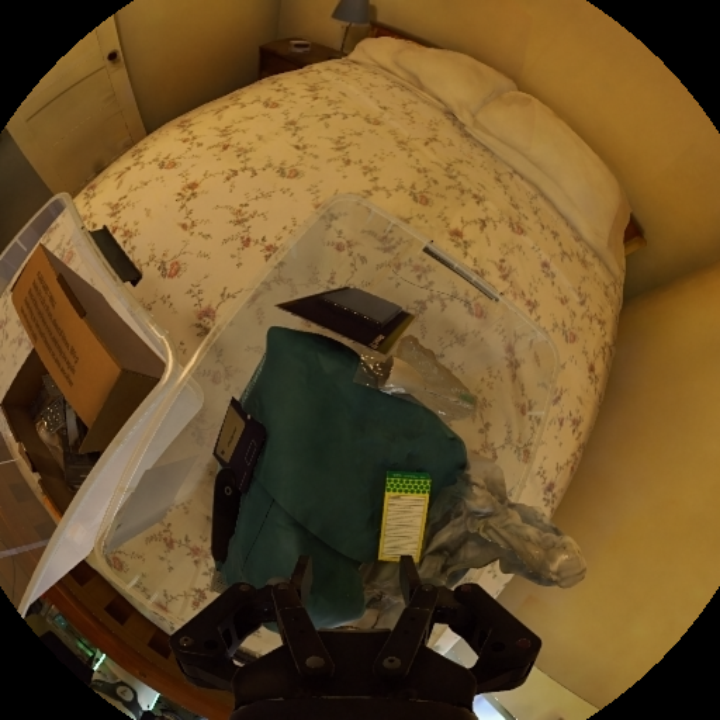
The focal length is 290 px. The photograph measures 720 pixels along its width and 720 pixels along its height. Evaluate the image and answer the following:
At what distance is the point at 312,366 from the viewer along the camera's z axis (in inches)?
12.08

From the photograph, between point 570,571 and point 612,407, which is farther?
point 612,407

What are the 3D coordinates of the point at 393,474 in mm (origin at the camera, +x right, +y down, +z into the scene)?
(34, 119, 287)

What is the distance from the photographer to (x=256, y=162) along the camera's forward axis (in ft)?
1.856

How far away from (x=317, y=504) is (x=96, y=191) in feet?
2.865

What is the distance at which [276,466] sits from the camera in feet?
0.876

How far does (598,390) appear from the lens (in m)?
0.680

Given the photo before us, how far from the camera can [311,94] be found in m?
0.659

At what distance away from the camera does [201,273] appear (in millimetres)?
495

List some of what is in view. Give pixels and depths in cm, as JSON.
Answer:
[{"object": "crumpled grey material", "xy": [450, 544], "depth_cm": 28.8}, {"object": "yellow box", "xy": [401, 537], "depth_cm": 26.7}, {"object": "dark package", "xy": [341, 314], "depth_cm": 33.4}, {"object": "pillow", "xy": [584, 206], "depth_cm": 73.3}, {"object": "black oval case", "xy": [225, 484], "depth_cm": 29.5}]

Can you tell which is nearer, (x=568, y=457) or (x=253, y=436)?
(x=253, y=436)

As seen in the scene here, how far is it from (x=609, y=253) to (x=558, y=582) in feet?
3.875

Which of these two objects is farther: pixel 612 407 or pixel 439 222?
pixel 612 407

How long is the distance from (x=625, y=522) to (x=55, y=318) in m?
1.300

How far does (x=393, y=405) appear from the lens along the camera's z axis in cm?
31.6

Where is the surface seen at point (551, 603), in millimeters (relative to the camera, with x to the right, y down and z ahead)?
(553, 703, 501)

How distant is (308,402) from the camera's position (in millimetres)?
293

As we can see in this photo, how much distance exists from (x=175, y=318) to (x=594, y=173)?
55.33 inches
